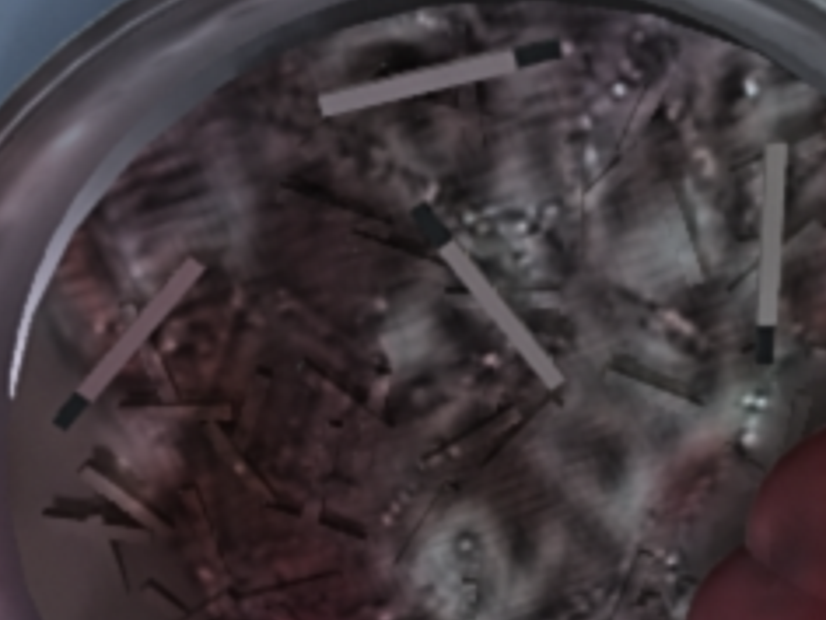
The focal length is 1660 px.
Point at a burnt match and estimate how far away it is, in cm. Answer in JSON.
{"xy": [768, 250], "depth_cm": 18.5}
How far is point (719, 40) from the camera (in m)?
0.183
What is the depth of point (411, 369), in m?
0.195
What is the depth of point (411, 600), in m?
0.209
